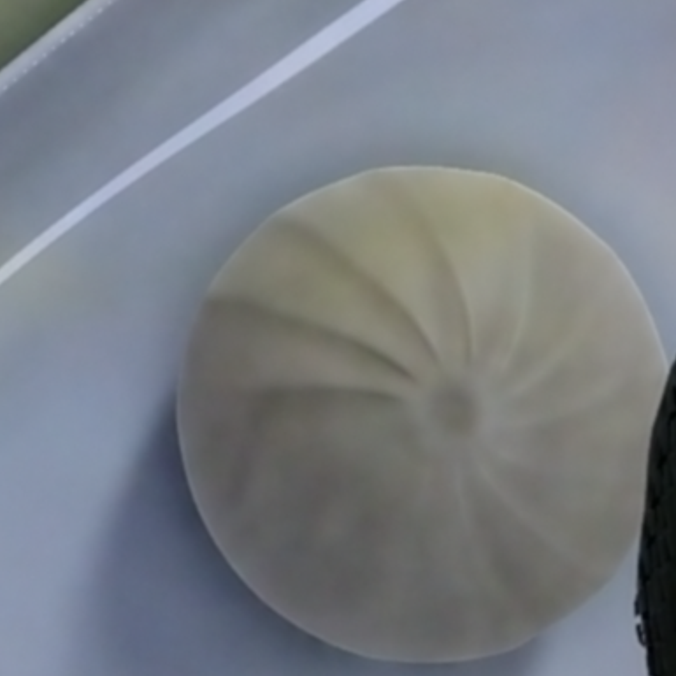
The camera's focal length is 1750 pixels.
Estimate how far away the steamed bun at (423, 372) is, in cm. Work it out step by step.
Real size ≈ 5.0 cm
Opposite edges: (373, 658), (459, 170)
Size in pixels = sqrt((459 - 373)^2 + (658 - 170)^2) = 496 px
Distance from the camera = focal length * real size / size in pixels = 1750 * 5.0 / 496 = 17.6 cm
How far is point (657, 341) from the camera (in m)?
0.18
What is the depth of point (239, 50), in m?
0.20
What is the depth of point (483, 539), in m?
0.17
